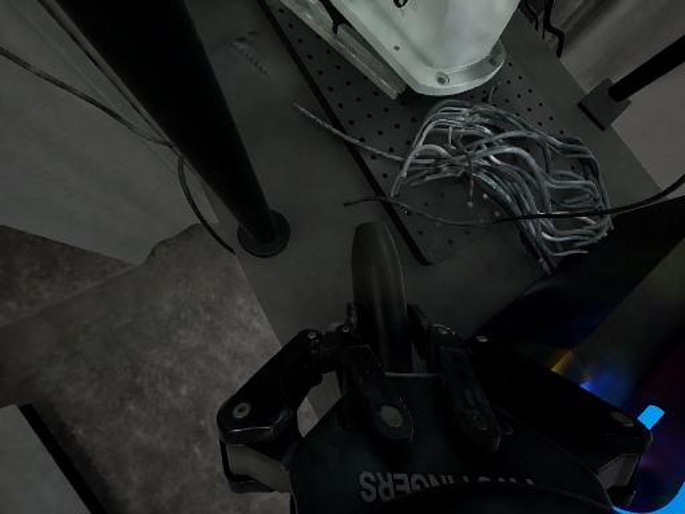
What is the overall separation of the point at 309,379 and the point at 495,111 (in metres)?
0.328

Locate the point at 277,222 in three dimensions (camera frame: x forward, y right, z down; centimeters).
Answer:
(21.7, -6.6, -3.5)

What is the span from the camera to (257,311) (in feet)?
3.279

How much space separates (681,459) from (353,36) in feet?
1.358

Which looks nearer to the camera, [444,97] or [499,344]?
[499,344]

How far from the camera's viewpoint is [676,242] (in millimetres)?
187

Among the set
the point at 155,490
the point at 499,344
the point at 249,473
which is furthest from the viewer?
the point at 155,490

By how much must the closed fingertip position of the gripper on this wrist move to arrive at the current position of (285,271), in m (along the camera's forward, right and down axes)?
(0.051, -0.087, -0.031)

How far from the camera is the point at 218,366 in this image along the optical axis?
0.927 meters

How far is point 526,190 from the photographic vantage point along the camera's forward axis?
235mm

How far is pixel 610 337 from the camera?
15.3 cm

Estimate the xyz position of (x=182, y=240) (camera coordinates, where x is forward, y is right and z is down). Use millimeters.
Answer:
(1004, -752, -79)

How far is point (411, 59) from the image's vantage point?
0.724 ft

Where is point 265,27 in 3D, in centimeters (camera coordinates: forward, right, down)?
(28.0, -10.1, -30.1)

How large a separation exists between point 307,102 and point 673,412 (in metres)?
0.396

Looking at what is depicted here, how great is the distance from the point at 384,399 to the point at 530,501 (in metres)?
0.043

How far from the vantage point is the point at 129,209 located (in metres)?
0.724

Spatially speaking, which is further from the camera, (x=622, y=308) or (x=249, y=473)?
(x=622, y=308)

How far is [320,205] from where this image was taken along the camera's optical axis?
0.239m

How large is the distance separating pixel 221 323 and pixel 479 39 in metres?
1.137

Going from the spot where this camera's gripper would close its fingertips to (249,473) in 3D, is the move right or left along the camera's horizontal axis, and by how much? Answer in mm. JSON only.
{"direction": "left", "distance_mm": 59}

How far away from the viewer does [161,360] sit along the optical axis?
895 millimetres

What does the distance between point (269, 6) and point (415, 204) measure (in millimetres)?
310

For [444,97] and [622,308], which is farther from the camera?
[444,97]

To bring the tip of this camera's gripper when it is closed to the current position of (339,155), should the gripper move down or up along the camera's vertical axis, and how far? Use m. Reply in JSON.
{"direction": "up", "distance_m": 0.166}

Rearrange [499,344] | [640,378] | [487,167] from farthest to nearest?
[487,167] > [640,378] > [499,344]

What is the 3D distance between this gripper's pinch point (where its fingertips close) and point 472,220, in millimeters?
171
